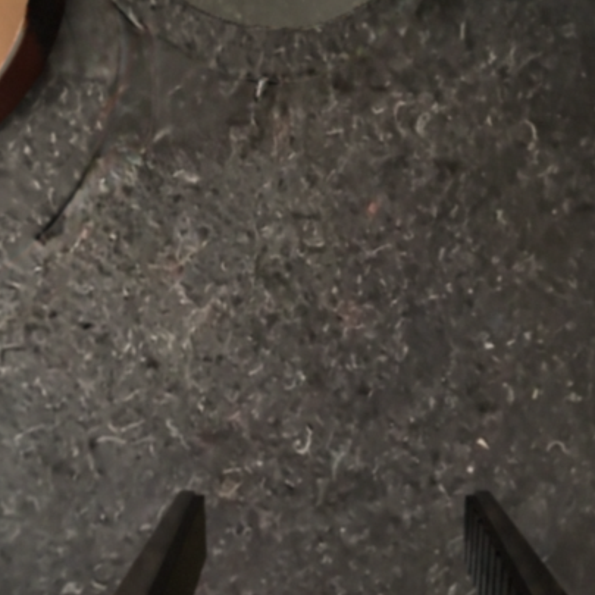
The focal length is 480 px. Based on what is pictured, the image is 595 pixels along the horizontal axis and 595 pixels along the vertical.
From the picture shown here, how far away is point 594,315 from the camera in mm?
290

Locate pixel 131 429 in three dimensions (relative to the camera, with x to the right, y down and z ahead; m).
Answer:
(-0.104, 0.083, 0.308)

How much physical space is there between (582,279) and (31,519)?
0.386 metres

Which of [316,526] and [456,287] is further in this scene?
[316,526]

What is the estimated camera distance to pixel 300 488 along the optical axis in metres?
0.318

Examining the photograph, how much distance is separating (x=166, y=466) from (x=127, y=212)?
0.531 feet

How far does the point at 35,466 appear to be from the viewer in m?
0.317

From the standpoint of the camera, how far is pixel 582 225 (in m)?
0.278

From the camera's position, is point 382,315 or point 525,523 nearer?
point 382,315

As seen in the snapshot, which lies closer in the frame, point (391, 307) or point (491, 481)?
point (391, 307)

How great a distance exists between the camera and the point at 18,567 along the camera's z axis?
0.339m

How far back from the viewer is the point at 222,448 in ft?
1.021

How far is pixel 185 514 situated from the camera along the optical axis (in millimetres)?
130

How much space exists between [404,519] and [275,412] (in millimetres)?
118

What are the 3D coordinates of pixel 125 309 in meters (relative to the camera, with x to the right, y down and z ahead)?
(-0.101, 0.007, 0.290)

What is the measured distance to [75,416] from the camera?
30.6cm

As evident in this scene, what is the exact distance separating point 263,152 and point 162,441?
19.0 cm

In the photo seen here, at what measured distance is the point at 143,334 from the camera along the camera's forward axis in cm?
29.3

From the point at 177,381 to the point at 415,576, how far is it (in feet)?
0.709

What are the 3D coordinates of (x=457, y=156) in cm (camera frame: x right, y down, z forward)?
(9.2, -8.0, 27.1)

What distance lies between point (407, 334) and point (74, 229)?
0.204m
